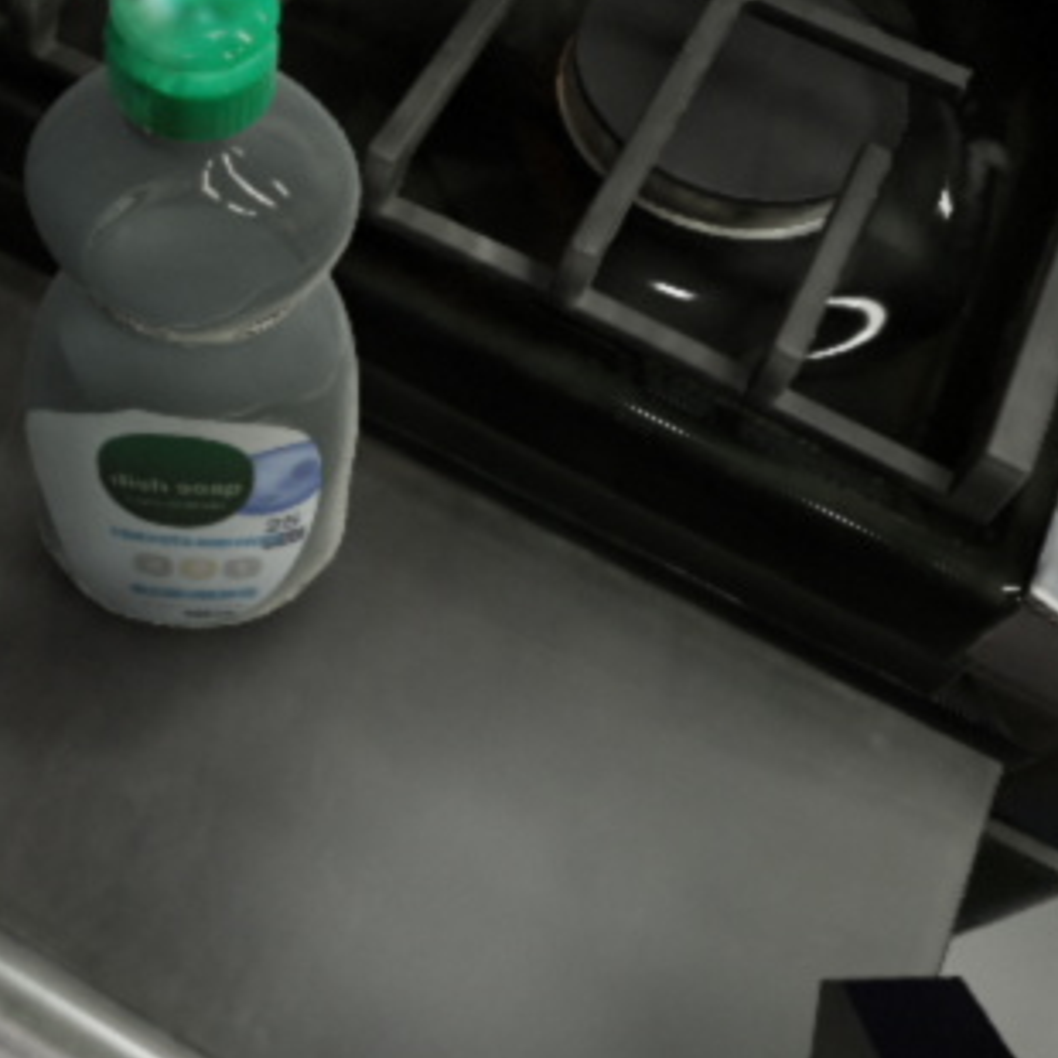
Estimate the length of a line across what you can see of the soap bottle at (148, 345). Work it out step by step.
True size ≈ 7.4 cm
Endpoints: (27, 344), (354, 349)
Apparent size = sqrt((354 - 27)^2 + (349 - 344)^2) = 327 px
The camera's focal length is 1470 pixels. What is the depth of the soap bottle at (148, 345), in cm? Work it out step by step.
Distance = focal length * true size / apparent size = 1470 * 7.4 / 327 = 33.3 cm
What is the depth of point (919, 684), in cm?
43.1
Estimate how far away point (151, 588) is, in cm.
40.9
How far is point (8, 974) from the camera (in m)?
0.38
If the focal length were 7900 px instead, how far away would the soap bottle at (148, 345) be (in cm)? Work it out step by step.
Distance = focal length * true size / apparent size = 7900 * 7.4 / 327 = 178.8 cm
